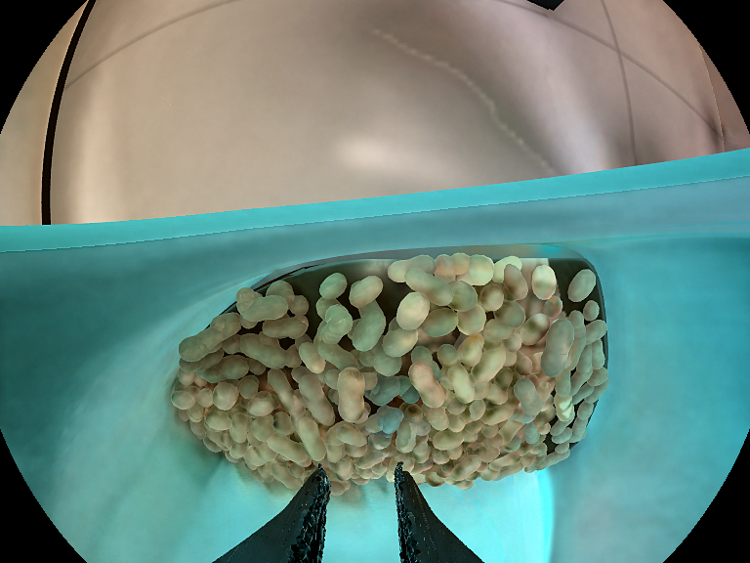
lateral correction for the peanut pod at column 552, row 367:
right by 0.11 metres
the point at column 446, row 522 left-right relation to gripper:
right
the peanut pod at column 552, row 367 depth from viewpoint:
0.13 metres
the point at column 264, row 294 alignment move from the gripper axis:
left by 0.06 metres; up by 0.06 metres
